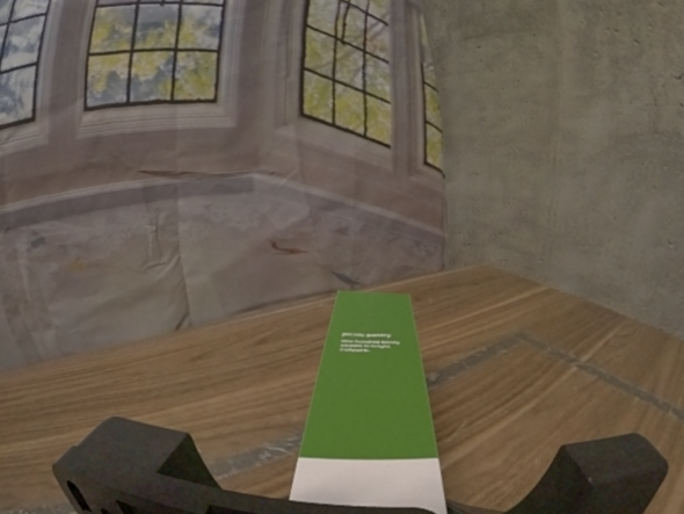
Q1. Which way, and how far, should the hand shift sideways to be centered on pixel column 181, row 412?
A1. Maybe 18 centimetres to the left.

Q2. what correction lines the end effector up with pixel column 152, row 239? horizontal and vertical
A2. Shift it 27 centimetres to the left and 9 centimetres up.

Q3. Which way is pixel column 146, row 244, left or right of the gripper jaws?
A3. Easy: left.

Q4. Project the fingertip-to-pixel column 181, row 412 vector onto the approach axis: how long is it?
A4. 12 centimetres.

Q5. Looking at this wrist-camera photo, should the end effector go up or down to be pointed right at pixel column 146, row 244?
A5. Head up to aim at pixel column 146, row 244.

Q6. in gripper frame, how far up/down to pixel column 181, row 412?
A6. In the gripper frame, the vertical correction needed to align with pixel column 181, row 412 is 5 centimetres down.

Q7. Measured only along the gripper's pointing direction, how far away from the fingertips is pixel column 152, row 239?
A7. Roughly 26 centimetres ahead of the tips.

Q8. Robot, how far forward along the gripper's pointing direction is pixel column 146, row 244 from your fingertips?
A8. 25 centimetres forward.

